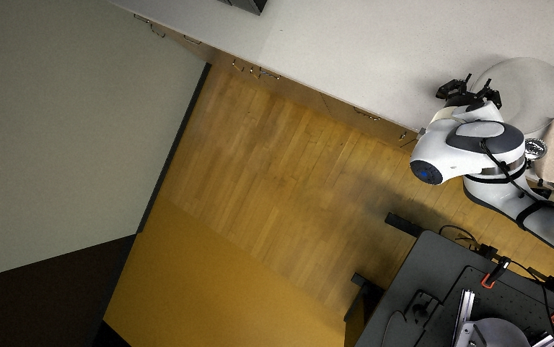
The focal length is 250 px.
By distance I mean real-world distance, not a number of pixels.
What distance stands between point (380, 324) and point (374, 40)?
95.0 centimetres

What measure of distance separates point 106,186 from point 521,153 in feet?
6.611

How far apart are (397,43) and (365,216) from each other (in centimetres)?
112.0

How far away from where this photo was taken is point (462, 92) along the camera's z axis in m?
0.611

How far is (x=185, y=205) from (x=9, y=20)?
4.732 ft

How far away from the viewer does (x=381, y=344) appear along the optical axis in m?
0.861

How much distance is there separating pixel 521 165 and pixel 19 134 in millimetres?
1763

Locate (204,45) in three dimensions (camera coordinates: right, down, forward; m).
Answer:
(-0.375, -0.659, 1.298)

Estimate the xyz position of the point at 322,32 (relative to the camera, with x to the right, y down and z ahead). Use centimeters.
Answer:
(15.6, -48.6, 87.0)

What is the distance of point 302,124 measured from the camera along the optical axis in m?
1.775

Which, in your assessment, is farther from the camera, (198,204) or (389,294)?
(198,204)

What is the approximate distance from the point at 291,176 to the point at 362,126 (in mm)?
621

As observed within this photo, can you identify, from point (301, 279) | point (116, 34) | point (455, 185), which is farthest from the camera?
point (301, 279)

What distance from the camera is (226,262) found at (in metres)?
1.978

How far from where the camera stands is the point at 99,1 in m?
1.165

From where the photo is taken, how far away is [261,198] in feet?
6.165

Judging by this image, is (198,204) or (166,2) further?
(198,204)

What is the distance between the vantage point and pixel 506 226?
55.91 inches

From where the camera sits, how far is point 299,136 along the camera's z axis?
178.2 centimetres

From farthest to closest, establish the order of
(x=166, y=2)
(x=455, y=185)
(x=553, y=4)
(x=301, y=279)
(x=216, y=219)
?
(x=216, y=219) > (x=301, y=279) > (x=455, y=185) > (x=166, y=2) > (x=553, y=4)

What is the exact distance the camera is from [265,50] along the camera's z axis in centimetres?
93.6

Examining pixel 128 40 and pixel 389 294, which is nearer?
pixel 389 294

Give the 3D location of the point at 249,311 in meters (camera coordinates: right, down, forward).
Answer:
(-0.207, 1.058, 1.921)
